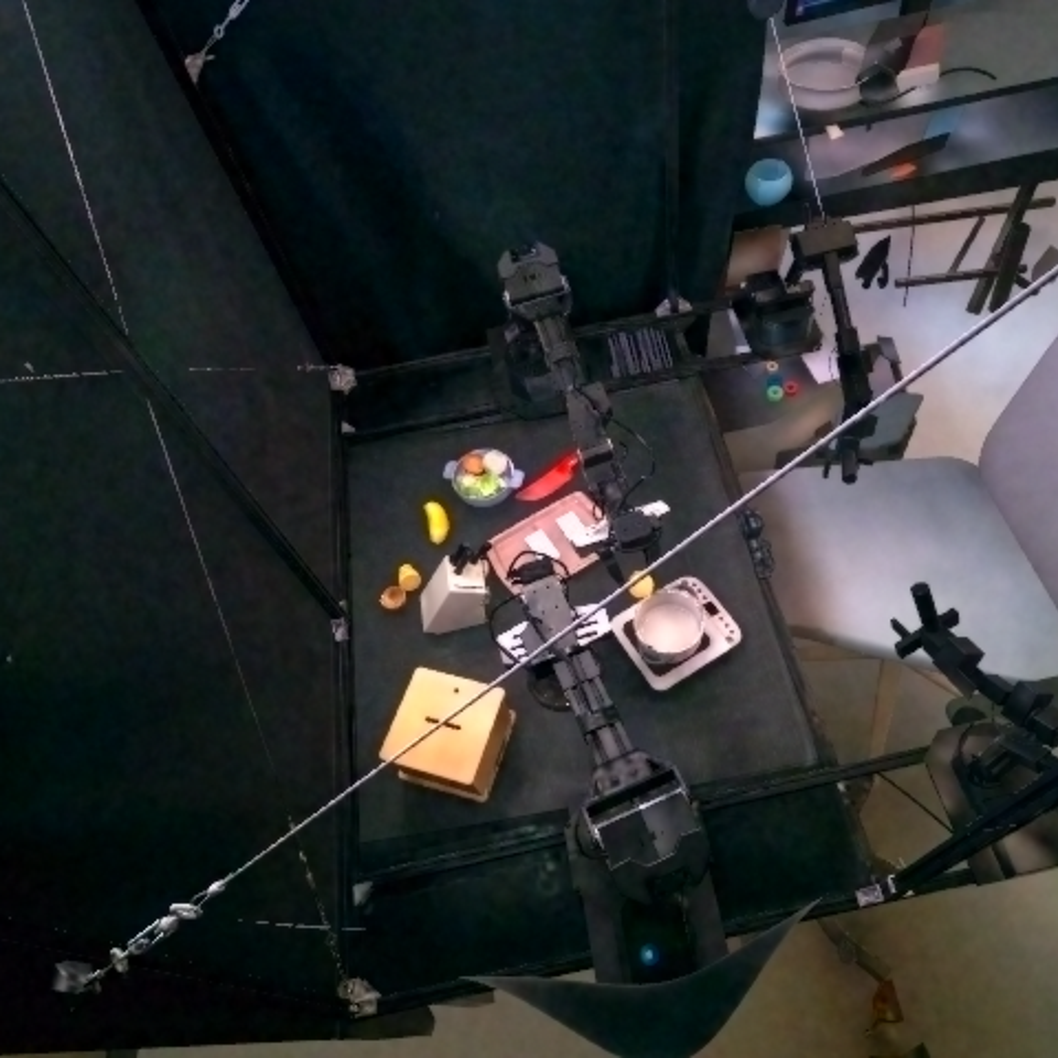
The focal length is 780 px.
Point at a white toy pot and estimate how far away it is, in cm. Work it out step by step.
Pixel: (682, 620)
Edges: (661, 588), (679, 660)
Size in pixels = √((679 − 661)² + (660 − 588)²) = 74 px
Actual size ≈ 12.3 cm
Depth = focal length × actual size / size in pixels = 780 × 12.3 / 74 = 129.6 cm
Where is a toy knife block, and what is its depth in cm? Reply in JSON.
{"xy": [448, 611], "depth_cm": 131.8}
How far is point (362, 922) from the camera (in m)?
1.142
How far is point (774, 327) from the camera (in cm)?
158.5
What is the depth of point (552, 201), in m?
1.516
